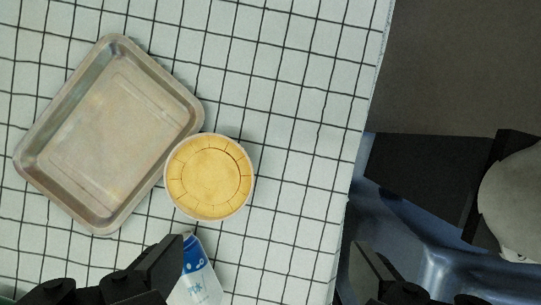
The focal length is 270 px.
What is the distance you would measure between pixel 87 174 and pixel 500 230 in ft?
1.93

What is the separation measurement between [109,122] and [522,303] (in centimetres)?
65.3

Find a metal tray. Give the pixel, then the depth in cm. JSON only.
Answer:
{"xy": [80, 143], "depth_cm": 40.2}

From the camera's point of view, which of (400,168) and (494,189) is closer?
(494,189)

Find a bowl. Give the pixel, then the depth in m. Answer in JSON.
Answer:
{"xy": [203, 218], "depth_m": 0.361}

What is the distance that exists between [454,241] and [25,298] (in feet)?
2.08

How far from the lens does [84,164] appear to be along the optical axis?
0.41 m

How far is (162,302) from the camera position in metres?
0.08

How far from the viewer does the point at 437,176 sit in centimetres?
49.0

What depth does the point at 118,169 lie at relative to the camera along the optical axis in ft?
1.33

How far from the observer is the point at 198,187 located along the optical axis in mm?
368

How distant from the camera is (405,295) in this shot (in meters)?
0.09

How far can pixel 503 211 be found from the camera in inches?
14.03

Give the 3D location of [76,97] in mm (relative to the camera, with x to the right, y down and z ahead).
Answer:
(-277, -78, 392)

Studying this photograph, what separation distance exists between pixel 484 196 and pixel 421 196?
0.472 feet

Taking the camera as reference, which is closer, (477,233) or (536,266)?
(477,233)

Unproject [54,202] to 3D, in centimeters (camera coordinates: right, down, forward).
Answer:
(-31.4, 7.2, 39.9)

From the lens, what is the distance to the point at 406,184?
58.7 cm

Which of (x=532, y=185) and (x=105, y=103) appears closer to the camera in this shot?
(x=532, y=185)
